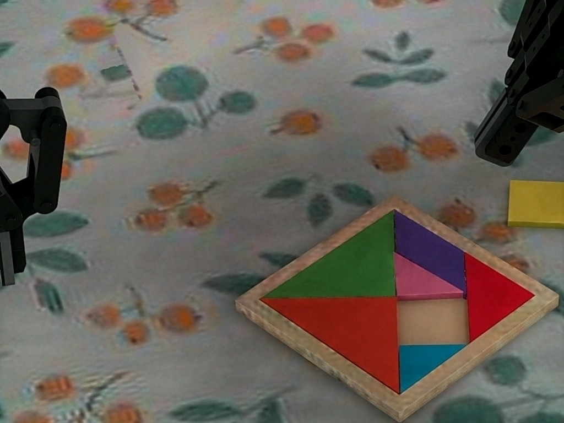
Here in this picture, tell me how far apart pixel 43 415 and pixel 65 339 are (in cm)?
5.6

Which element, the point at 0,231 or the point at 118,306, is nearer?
the point at 0,231

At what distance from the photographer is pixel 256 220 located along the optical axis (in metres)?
1.208

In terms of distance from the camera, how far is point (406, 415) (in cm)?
108.5

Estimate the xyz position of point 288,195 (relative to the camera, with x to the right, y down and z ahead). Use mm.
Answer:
(4, -9, 1224)

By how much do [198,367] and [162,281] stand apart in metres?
0.070

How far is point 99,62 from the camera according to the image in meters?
1.328

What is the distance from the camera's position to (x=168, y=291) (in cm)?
116.6

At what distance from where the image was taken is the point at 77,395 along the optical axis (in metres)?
1.109

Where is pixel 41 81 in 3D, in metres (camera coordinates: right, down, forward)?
(-0.145, -0.078, 1.316)

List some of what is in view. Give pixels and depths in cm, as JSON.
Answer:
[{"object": "wooden tangram tray", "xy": [442, 324], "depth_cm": 113.4}]

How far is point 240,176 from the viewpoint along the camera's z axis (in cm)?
123.8

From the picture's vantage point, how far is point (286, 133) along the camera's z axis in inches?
49.89

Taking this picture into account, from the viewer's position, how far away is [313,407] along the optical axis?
109.5cm

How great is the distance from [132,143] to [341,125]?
0.122 meters

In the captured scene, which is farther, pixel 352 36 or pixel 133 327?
pixel 352 36

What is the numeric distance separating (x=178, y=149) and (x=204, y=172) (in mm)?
27

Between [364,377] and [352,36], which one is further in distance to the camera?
[352,36]
